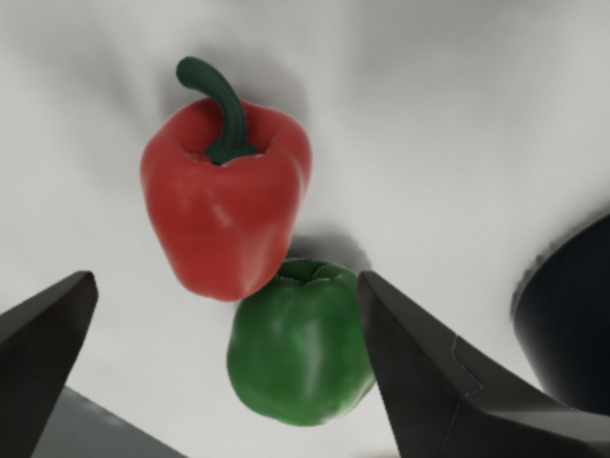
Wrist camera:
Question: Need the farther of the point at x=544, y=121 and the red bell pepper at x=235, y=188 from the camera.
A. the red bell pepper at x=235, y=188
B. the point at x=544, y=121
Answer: B

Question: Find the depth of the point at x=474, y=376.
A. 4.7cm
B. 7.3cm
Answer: B

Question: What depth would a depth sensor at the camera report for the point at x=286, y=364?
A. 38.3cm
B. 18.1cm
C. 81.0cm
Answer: B

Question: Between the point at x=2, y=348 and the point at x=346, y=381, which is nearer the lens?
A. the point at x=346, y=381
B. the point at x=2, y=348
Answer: B

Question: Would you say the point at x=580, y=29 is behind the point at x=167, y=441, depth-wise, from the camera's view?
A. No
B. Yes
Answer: A

